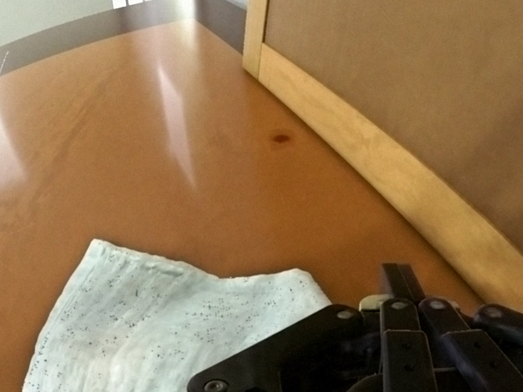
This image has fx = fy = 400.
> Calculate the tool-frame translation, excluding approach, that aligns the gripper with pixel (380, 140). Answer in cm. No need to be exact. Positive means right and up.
[1, 5]
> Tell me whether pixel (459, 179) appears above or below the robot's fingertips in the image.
Above
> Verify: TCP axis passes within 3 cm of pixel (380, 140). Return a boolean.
False
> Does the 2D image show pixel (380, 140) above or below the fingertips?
Above
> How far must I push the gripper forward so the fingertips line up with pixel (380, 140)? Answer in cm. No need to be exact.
11
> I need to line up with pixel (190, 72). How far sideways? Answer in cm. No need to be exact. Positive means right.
-18
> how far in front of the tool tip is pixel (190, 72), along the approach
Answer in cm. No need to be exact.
27
